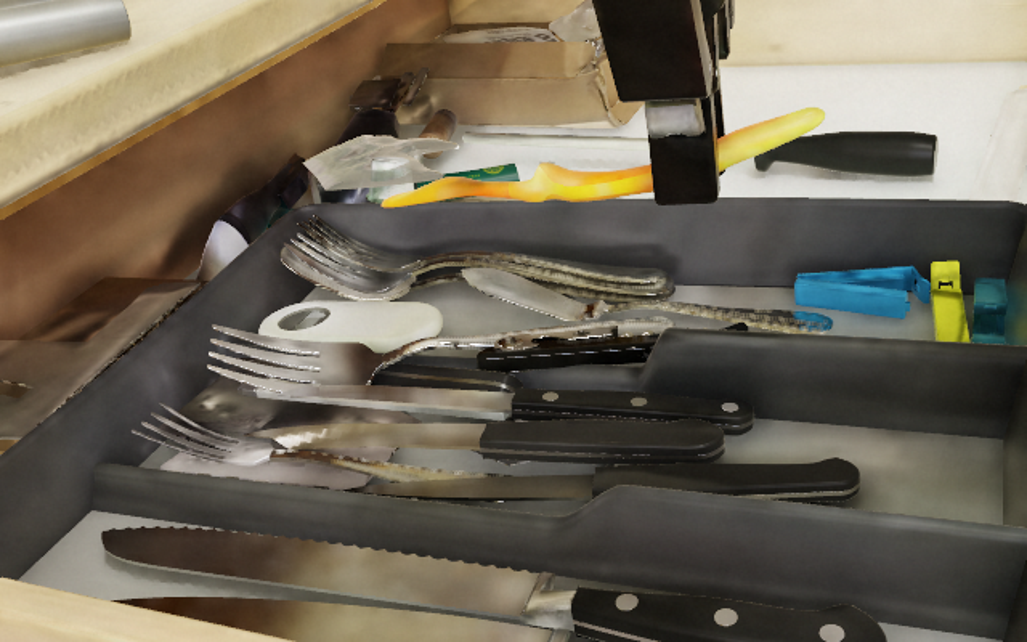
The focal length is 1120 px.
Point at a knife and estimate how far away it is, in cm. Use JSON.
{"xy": [694, 432], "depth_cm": 45.6}
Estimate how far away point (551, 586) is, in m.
0.401
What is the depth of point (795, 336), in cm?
47.1
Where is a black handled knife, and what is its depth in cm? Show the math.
Position in the image: (525, 402)
Opposite edges: (301, 388), (754, 418)
Size in pixels = sqrt((754 - 301)**2 + (418 - 388)**2) = 454 px
Actual size ~ 20.5 cm
Depth = focal length * actual size / size in pixels = 1120 * 20.5 / 454 = 50.6 cm
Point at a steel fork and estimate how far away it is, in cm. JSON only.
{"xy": [344, 368], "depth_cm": 54.1}
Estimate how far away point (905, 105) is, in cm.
81.3
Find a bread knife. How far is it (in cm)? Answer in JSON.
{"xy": [732, 621], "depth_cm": 36.3}
